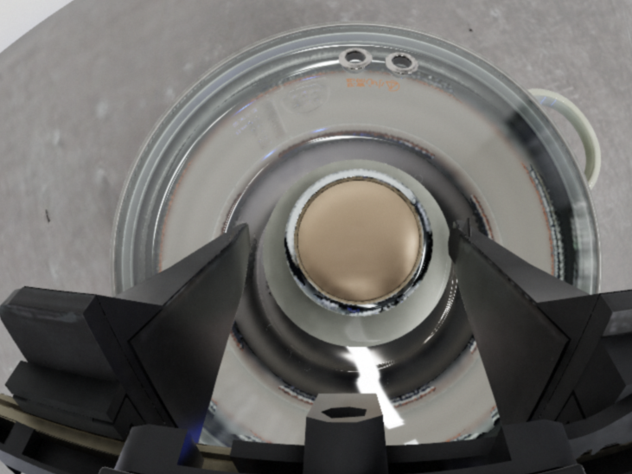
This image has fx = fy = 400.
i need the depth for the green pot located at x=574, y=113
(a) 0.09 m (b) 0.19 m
b
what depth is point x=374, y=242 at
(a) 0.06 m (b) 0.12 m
b
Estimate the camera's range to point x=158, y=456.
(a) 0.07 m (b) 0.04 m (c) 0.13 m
b
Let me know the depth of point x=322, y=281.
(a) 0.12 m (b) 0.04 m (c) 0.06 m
a
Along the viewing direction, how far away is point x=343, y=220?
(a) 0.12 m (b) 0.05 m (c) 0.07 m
a
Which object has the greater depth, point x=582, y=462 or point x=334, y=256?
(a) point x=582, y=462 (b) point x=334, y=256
b
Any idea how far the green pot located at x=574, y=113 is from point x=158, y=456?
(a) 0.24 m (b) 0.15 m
a
